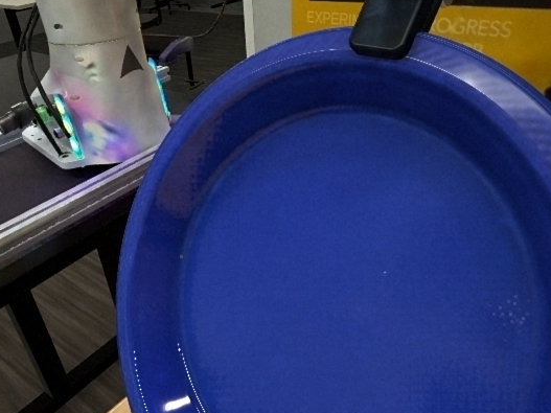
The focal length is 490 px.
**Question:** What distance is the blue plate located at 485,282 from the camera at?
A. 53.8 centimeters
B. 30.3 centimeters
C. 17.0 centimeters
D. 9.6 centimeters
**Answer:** C

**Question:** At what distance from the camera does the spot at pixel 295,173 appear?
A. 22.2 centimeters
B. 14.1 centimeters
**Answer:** A

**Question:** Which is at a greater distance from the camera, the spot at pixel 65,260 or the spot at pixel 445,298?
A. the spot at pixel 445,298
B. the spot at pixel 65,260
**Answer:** B

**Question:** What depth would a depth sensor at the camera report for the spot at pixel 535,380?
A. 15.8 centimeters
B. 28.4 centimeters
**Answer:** A

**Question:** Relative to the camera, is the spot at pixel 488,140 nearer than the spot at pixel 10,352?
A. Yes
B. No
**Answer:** A

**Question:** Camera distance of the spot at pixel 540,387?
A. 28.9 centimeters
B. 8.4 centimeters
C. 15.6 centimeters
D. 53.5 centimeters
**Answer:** C

